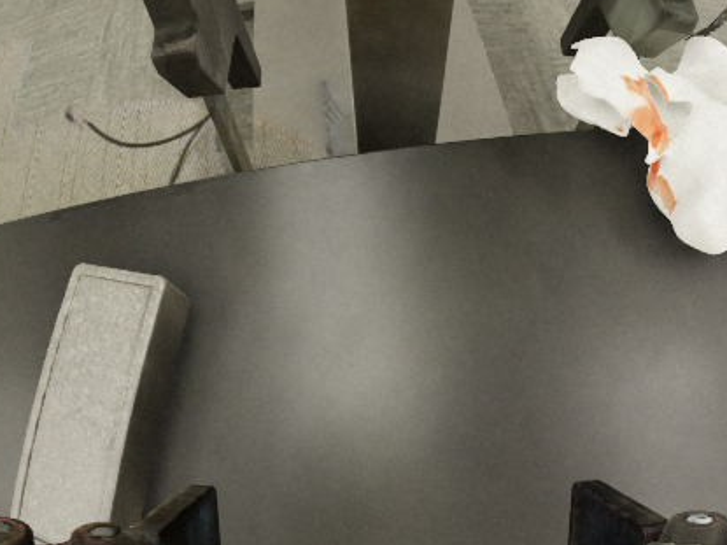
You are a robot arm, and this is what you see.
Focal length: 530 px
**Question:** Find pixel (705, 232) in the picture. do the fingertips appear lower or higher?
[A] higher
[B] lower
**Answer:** [B] lower

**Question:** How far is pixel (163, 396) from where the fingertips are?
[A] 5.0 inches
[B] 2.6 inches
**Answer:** [A] 5.0 inches

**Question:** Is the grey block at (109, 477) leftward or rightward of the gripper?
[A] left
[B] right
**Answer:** [A] left

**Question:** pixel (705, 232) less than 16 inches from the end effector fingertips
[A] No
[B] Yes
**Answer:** [B] Yes

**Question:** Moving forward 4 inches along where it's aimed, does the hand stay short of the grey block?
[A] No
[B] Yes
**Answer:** [A] No

